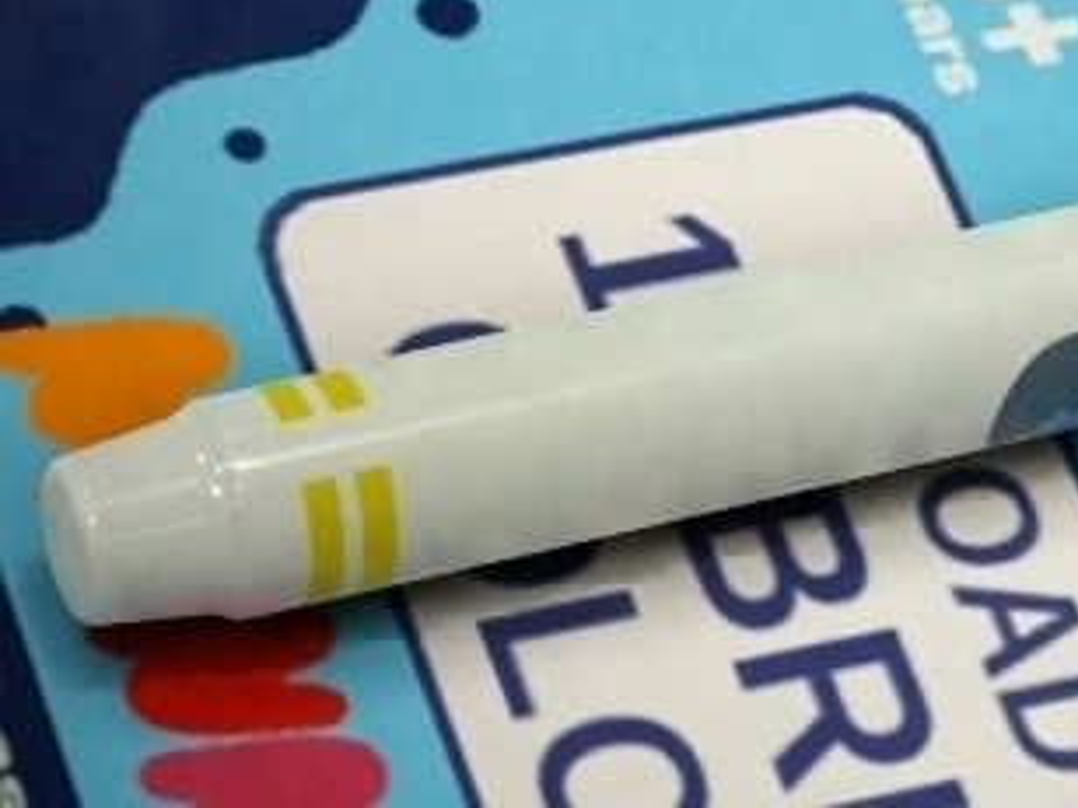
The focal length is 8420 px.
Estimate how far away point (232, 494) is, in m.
0.549
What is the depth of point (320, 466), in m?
0.551
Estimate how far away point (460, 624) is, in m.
0.562
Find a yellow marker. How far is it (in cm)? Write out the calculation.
Location: (953, 372)
Endpoints: (685, 291), (733, 507)
Span in the image = √((733 − 685)² + (507 − 291)²) = 221 px
Actual span ≈ 1.5 cm
Depth = focal length × actual span / span in the image = 8420 × 1.5 / 221 = 57.1 cm
